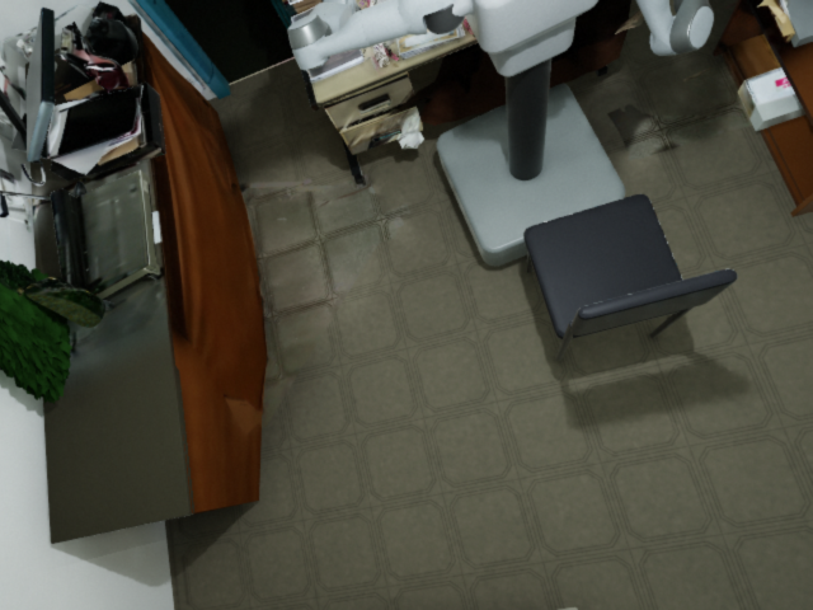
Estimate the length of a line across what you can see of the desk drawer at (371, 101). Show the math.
Physical size: about 32.9 cm
Opposite edges: (330, 118), (411, 85)
Size in pixels = sqrt((411 - 330)^2 + (118 - 85)^2) = 87 px
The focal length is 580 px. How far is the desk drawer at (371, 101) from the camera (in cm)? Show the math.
Depth = focal length * physical size / size in pixels = 580 * 32.9 / 87 = 219.3 cm
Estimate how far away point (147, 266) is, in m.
2.066
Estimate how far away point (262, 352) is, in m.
2.713
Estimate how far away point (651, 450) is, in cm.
218.7
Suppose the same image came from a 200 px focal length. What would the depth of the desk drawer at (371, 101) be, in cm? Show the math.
Depth = focal length * physical size / size in pixels = 200 * 32.9 / 87 = 75.6 cm
